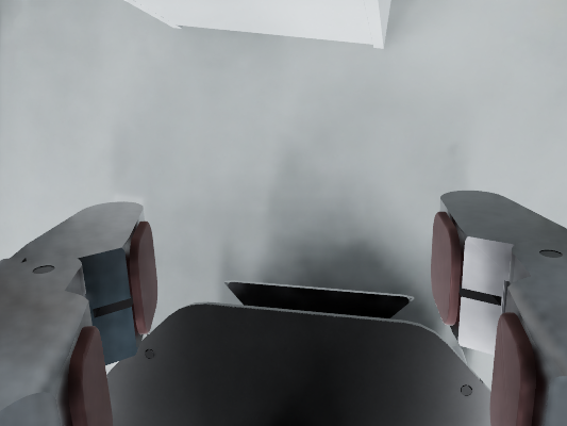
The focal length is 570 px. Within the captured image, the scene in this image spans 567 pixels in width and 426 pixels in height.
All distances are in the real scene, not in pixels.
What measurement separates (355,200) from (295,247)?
0.124 meters

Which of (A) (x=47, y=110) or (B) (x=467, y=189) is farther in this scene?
(A) (x=47, y=110)

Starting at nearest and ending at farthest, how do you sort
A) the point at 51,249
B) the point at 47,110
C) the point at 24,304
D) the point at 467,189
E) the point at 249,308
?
the point at 24,304
the point at 51,249
the point at 249,308
the point at 467,189
the point at 47,110

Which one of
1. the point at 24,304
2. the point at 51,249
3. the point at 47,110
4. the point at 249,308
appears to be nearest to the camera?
the point at 24,304

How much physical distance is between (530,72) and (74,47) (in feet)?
2.378

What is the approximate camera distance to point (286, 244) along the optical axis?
0.924m

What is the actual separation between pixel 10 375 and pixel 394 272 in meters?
0.834

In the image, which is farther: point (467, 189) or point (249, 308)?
point (467, 189)

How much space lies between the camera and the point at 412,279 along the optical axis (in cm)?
89.1

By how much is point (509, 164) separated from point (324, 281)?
13.01 inches

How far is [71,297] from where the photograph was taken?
0.120 m

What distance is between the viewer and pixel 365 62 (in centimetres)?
87.1

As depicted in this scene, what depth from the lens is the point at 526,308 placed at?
11.1 cm

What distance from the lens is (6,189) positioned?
3.322 feet

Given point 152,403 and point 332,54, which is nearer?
point 152,403

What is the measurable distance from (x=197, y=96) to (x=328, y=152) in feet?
0.765

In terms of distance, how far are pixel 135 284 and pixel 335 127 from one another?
2.485 feet

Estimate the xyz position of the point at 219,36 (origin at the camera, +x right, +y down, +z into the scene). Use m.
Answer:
(-0.102, -0.281, 0.910)

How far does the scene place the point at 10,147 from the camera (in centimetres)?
100.3

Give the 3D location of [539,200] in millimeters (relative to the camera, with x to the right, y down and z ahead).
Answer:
(377, -18, 844)

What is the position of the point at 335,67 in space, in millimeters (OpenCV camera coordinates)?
(80, -224, 880)

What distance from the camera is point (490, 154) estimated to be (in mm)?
850

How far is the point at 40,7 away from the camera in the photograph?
0.964 metres
